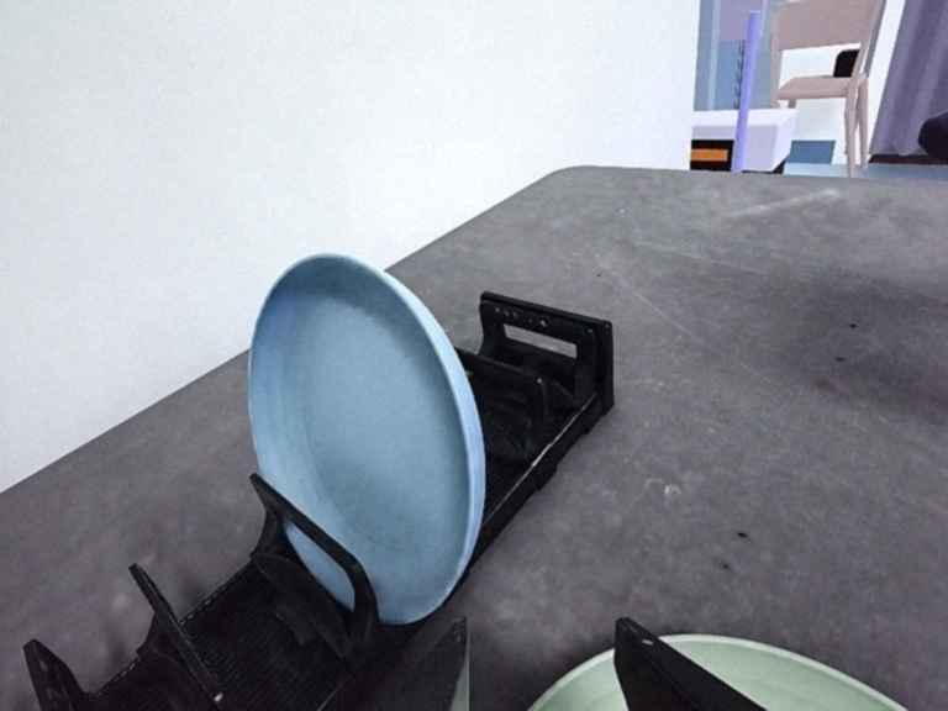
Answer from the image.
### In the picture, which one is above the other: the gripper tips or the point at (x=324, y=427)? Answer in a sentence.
The point at (x=324, y=427) appears above the gripper tips in the picture.

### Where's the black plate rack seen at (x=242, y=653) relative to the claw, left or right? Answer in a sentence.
To center on the black plate rack seen at (x=242, y=653), the arm must translate left.

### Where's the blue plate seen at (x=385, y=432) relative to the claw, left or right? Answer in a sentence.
To center on the blue plate seen at (x=385, y=432), the arm must translate left.

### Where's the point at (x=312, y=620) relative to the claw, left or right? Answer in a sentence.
To center on the point at (x=312, y=620), the arm must translate left.

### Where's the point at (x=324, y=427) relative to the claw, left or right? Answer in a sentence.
To center on the point at (x=324, y=427), the arm must translate left.

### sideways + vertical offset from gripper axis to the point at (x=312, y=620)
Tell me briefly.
You'd move 0.103 m left and 0.088 m down.

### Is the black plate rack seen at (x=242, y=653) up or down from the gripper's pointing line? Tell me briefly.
It's down.

